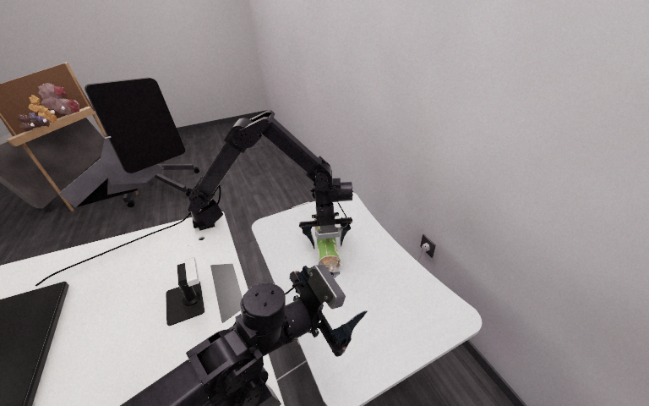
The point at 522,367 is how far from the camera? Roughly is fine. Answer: About 1.05 meters from the camera.
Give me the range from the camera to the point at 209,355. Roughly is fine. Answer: Depth: 0.41 meters.
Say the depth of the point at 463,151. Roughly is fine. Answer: Close to 1.02 meters.
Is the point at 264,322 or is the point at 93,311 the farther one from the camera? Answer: Probably the point at 93,311.
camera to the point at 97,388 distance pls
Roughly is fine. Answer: Approximately 0.57 meters.
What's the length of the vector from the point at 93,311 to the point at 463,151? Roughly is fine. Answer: It comes to 1.20 meters.
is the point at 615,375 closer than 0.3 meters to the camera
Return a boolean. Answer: False
